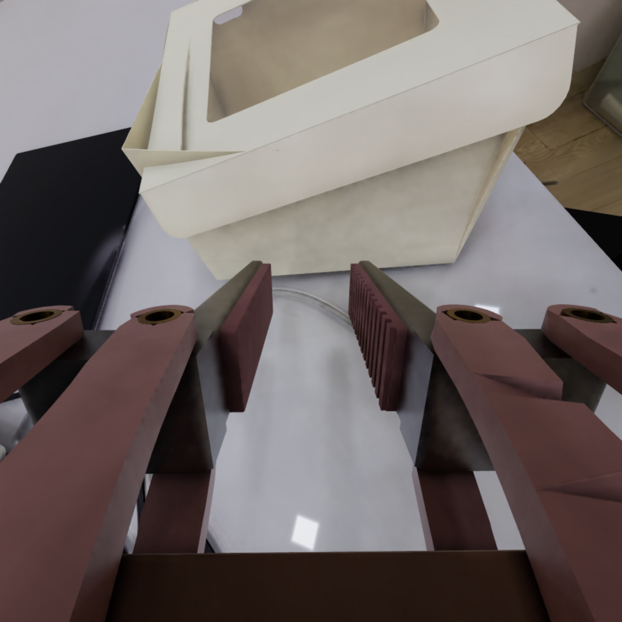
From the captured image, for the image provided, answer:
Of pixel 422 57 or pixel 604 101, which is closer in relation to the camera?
pixel 422 57

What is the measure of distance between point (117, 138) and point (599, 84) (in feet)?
5.079

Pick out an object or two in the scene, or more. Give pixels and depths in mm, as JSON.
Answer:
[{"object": "off-white cable", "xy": [347, 320], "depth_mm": 154}]

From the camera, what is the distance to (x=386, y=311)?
64 mm

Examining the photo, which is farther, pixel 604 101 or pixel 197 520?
pixel 604 101

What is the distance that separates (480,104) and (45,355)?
107 millimetres

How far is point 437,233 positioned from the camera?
0.429 feet

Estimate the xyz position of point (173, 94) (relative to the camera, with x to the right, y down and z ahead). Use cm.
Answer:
(-5.4, -8.6, 11.9)

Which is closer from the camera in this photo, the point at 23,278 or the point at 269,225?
the point at 269,225

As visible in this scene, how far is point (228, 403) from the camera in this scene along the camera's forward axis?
6.1cm

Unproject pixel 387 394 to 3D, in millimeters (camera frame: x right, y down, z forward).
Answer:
(16, 17, 62)

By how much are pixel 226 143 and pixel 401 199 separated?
0.063 metres

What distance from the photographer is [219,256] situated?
0.485 feet

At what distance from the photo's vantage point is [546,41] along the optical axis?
7.2cm

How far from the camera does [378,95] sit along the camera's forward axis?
82 millimetres

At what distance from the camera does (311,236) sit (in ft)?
0.424

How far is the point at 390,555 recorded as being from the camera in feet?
0.064

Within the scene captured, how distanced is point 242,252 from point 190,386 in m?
0.107
